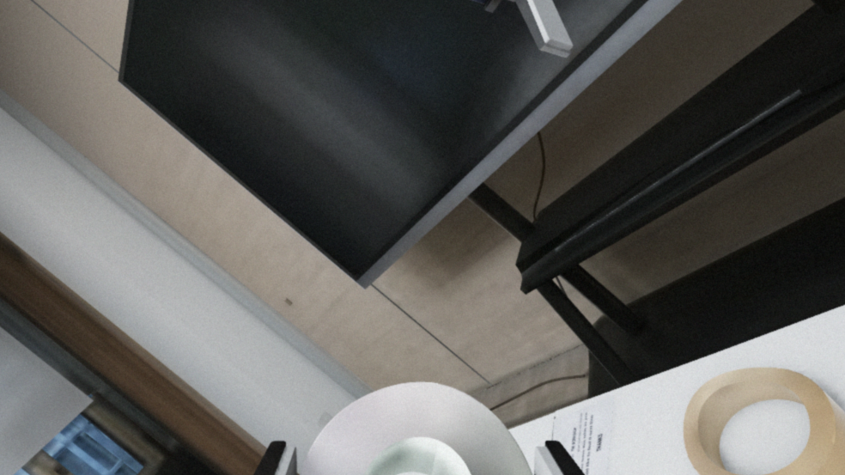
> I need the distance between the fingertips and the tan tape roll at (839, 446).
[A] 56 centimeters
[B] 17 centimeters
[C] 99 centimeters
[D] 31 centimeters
D
